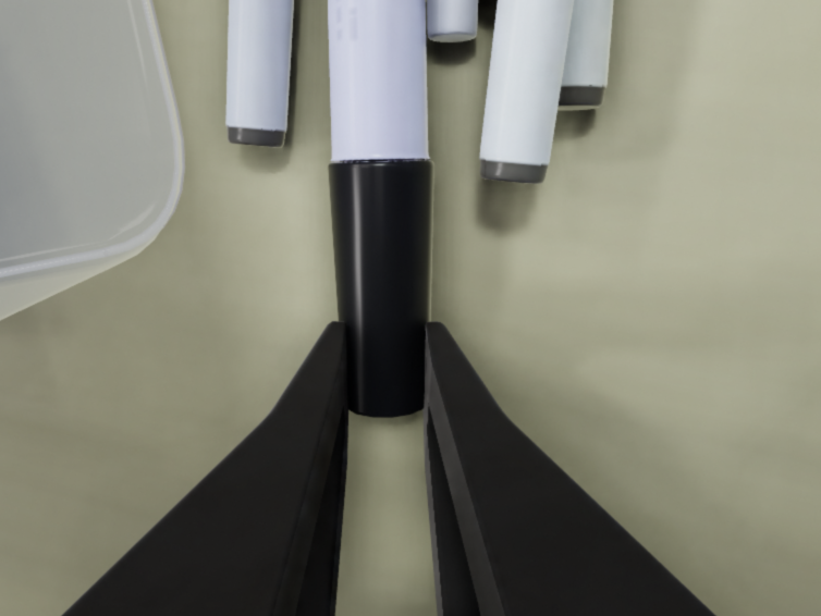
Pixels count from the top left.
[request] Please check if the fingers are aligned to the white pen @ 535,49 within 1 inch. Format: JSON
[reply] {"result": false}
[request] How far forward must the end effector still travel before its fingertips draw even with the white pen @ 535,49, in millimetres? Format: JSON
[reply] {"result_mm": 8}
